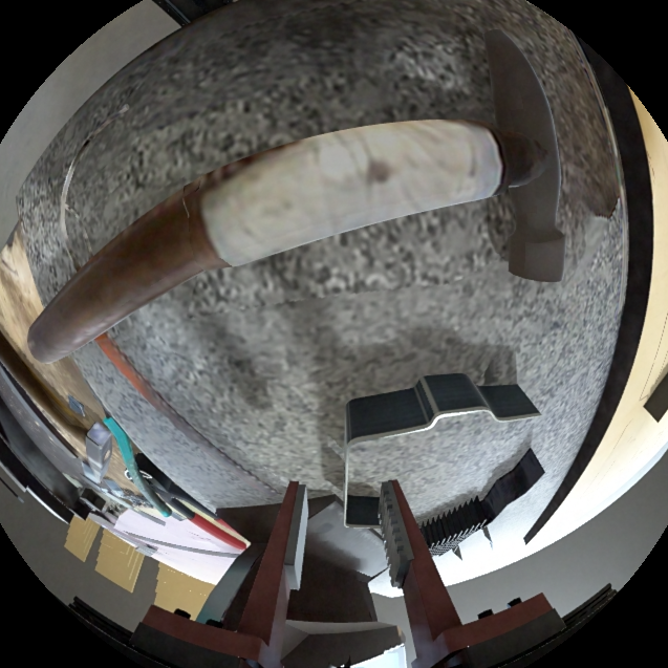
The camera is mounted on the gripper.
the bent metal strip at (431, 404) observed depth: 4 inches
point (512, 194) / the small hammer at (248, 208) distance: 3 inches
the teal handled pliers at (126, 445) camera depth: 6 inches
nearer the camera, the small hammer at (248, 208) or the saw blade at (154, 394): The small hammer
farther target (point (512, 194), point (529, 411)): Point (529, 411)
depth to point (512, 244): 3 inches
